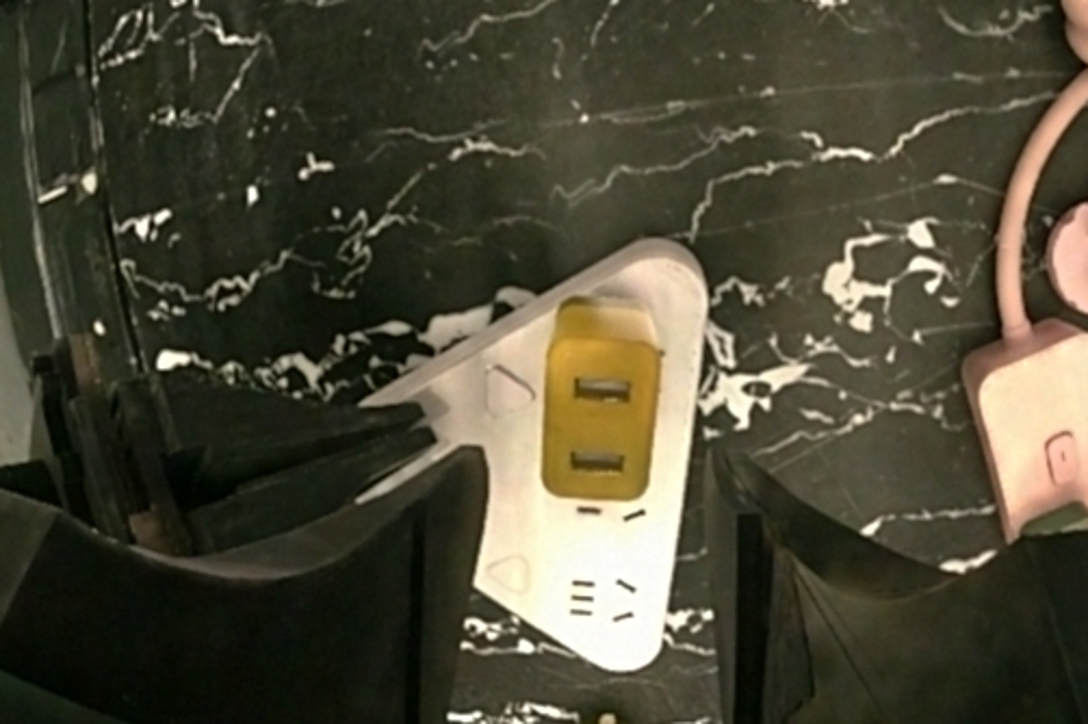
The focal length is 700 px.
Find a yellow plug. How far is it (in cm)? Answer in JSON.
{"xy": [584, 421], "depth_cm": 15.8}
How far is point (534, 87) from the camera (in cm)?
22.3
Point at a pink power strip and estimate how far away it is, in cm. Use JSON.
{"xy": [1052, 421], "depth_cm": 18.8}
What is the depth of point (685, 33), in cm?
21.0
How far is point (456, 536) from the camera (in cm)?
11.9
